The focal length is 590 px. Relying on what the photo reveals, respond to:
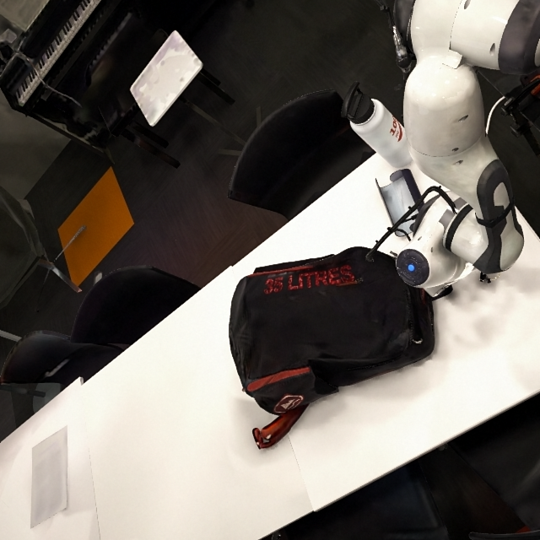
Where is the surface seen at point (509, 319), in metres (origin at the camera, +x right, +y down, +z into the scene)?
(0.512, 0.106, 1.268)

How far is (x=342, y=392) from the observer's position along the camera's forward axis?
1.462 metres

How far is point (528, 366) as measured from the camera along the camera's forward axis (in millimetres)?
1214

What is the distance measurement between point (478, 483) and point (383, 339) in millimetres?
910

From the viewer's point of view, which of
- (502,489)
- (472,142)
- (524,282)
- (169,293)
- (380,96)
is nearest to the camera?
(472,142)

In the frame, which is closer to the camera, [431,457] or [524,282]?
[524,282]

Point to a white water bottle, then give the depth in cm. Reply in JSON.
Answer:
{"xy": [378, 125], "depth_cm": 140.9}

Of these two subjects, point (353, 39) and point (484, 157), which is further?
point (353, 39)

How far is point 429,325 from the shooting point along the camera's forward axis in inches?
51.69

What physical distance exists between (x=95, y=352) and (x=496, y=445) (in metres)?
1.661

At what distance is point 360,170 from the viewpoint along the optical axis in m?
1.647

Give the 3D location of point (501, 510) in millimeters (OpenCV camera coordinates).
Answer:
(712, 738, 1820)

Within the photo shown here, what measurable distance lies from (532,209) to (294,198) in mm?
831

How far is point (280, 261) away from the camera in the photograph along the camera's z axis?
1726mm

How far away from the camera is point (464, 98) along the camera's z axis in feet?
2.481

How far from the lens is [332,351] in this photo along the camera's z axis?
1.330 metres

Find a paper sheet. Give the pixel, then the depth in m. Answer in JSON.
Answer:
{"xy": [54, 456], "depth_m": 2.105}

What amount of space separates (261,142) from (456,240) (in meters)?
1.005

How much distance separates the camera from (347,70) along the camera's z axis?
2844 millimetres
